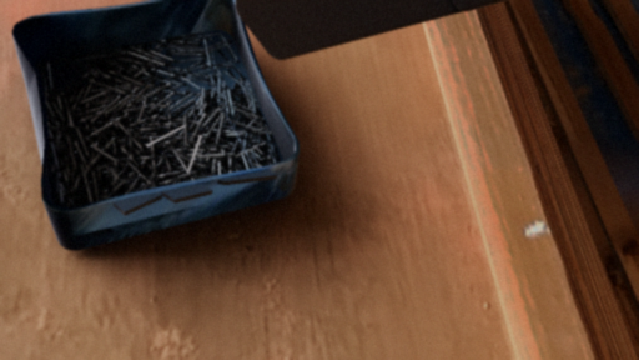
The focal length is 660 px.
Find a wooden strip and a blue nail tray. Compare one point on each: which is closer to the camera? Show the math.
Wooden strip: at (598, 28), depth: about 84.8 cm
Blue nail tray: at (35, 50), depth: about 31.1 cm
Depths: 31.1 < 84.8
Answer: blue nail tray
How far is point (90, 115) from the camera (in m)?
0.304
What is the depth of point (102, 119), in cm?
30.5
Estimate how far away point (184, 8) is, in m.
0.323
